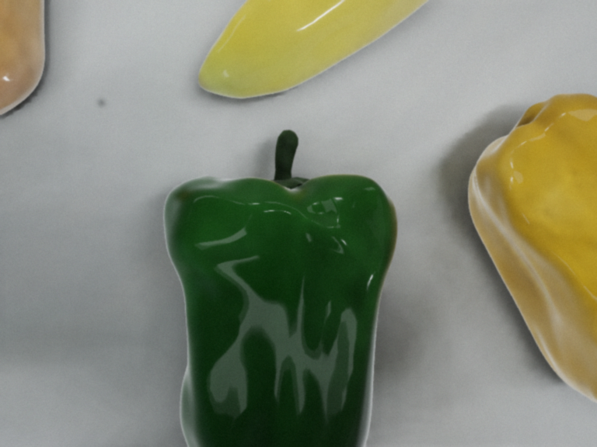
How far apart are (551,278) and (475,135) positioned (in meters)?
0.068

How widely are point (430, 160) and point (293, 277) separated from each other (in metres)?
0.087

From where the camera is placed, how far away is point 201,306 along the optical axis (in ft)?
0.578

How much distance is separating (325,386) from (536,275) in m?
0.074

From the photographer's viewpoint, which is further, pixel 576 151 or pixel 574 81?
pixel 574 81

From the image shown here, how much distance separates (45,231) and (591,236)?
0.178m

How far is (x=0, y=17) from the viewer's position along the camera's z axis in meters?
0.207

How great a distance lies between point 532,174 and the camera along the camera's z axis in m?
0.181

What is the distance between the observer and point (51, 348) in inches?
8.86

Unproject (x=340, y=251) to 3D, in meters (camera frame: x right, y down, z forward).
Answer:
(0.011, 0.007, 0.163)

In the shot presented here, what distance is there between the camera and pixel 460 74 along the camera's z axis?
23.2 centimetres

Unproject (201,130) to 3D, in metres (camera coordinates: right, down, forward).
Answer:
(-0.035, -0.033, 0.230)

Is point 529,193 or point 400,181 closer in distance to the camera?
point 529,193

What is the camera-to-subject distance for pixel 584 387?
19.5 centimetres

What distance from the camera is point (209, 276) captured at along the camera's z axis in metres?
0.173

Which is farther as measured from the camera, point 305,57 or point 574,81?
point 574,81

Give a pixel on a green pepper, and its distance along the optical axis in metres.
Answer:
[274, 308], 0.169 metres

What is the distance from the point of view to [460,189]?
9.03 inches
